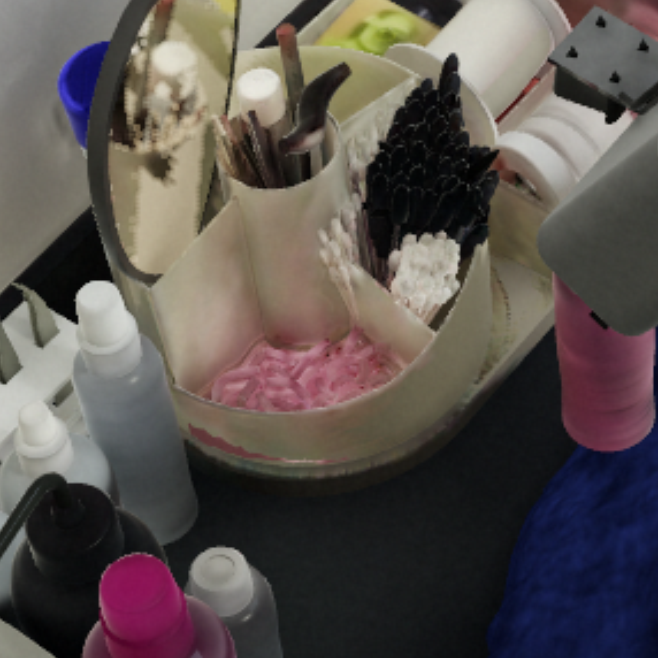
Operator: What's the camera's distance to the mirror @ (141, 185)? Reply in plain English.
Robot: Depth: 102.6cm.
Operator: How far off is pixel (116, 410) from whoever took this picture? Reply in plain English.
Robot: I'd say 105.1cm.
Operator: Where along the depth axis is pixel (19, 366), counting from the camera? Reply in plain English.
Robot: Roughly 109.1cm.
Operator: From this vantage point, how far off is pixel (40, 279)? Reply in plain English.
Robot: Approximately 112.7cm.
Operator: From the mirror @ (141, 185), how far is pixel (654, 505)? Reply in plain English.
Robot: Somewhere around 23.2cm.
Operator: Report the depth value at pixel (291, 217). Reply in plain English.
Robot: Around 107.2cm.
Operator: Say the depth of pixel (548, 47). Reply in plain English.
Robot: Maybe 116.7cm.
